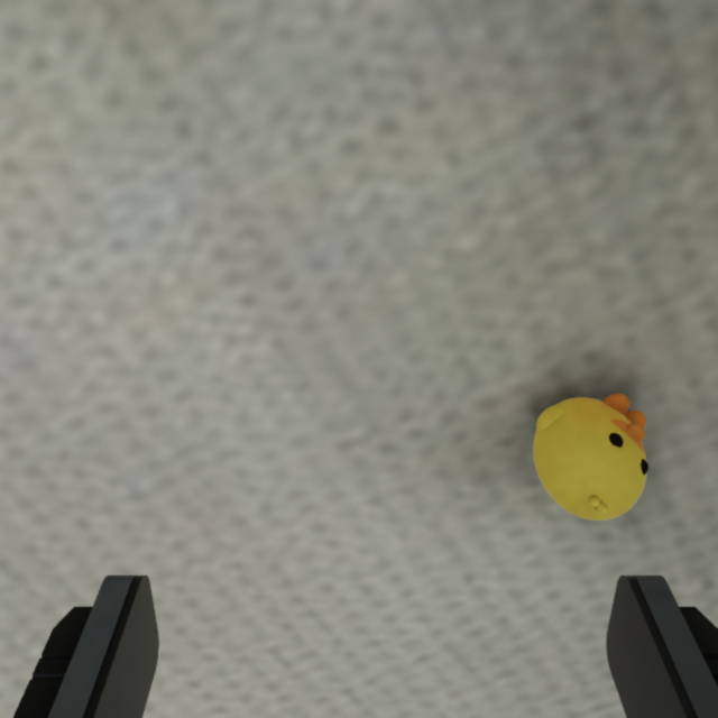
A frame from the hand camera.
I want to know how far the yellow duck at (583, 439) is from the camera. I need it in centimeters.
21.2cm.

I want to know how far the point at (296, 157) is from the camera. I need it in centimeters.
20.7cm.

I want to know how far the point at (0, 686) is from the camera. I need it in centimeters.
29.9cm.

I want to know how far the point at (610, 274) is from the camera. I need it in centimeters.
22.1cm.

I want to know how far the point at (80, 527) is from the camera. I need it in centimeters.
26.4cm.

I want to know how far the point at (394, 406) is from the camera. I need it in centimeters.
24.1cm.

